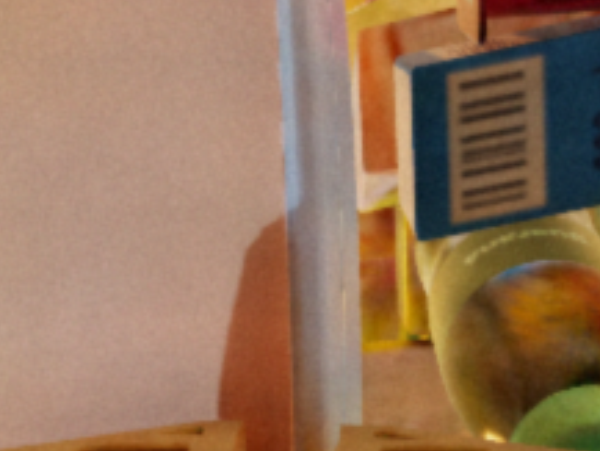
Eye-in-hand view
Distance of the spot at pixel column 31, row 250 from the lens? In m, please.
0.177 metres.
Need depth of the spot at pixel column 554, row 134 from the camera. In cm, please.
32.4 centimetres.
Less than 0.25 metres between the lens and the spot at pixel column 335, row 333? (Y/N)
Y.
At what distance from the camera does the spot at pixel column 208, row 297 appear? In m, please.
0.177 metres.
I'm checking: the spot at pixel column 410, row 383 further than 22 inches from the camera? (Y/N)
N.
